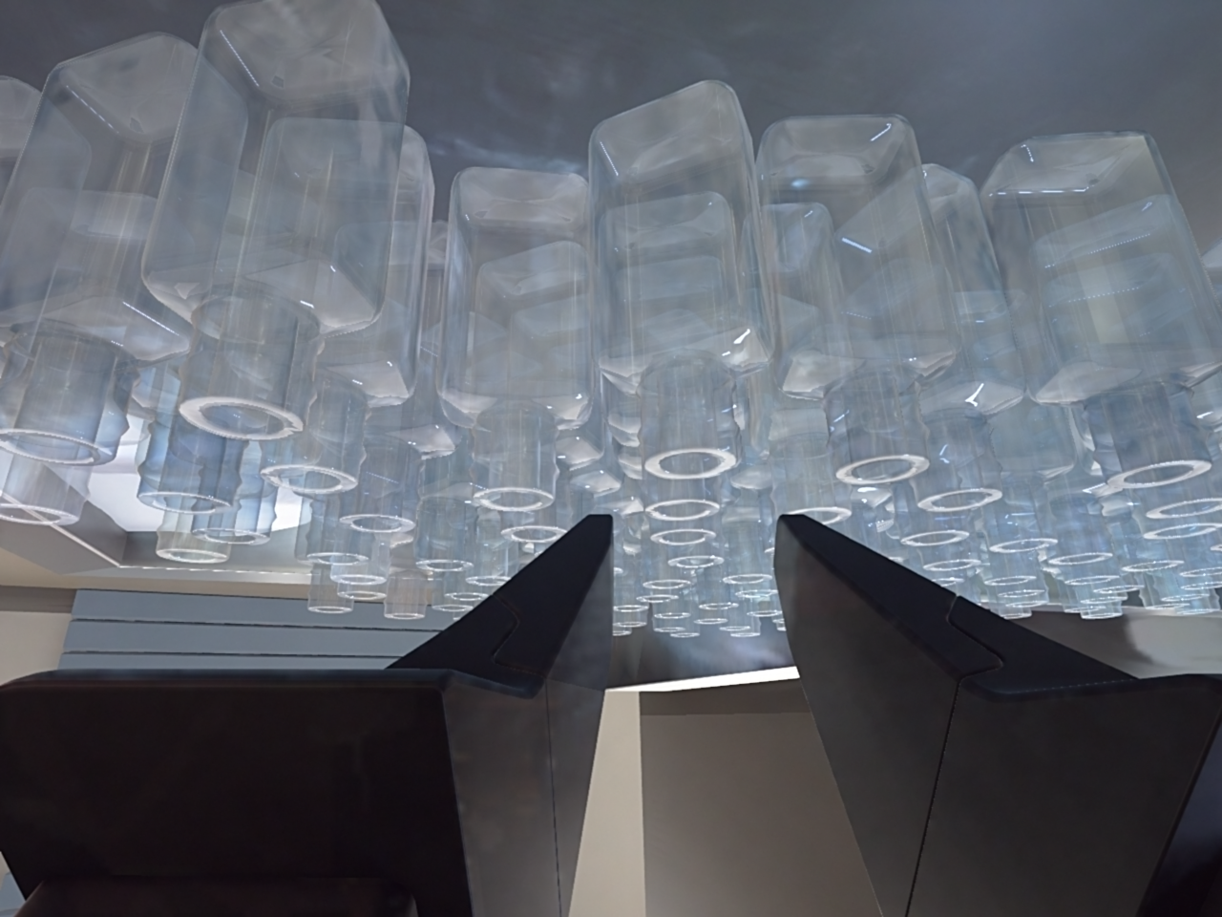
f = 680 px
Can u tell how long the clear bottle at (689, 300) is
81 mm
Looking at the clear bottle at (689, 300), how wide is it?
35 mm
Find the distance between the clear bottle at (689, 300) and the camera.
126 mm
